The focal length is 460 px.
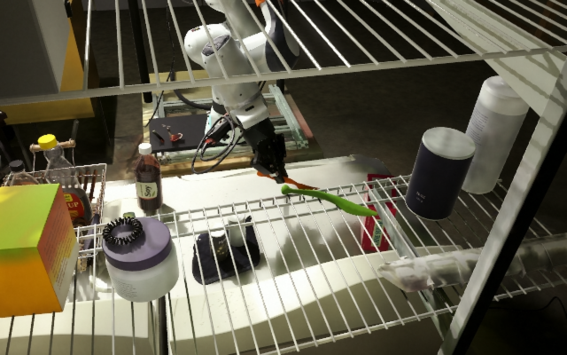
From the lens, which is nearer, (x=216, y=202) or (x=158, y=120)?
(x=216, y=202)

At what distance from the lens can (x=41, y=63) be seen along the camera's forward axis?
29.2cm

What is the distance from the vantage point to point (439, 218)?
790 mm

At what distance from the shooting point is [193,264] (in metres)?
1.09

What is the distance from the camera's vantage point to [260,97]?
997 mm

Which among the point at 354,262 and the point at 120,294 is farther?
the point at 354,262

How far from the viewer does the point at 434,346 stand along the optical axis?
1116 millimetres

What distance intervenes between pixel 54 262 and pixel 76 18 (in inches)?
80.80

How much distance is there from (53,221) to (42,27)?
37.9 cm

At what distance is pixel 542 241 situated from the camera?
723mm

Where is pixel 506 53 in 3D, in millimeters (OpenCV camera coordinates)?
(200, -111, 414)

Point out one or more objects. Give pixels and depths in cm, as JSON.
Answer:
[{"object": "white jar", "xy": [168, 273], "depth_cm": 62.9}, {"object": "dark blue cylindrical canister", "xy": [450, 152], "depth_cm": 71.8}, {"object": "soy sauce bottle", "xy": [143, 182], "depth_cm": 115.6}]

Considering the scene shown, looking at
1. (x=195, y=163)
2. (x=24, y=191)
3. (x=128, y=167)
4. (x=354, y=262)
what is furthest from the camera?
(x=128, y=167)

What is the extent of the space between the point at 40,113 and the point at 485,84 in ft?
7.46

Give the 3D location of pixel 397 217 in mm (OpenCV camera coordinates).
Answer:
(306, 109, 1243)

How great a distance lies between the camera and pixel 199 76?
205.5 centimetres

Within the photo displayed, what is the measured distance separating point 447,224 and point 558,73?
2268 millimetres

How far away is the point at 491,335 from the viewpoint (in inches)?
79.60
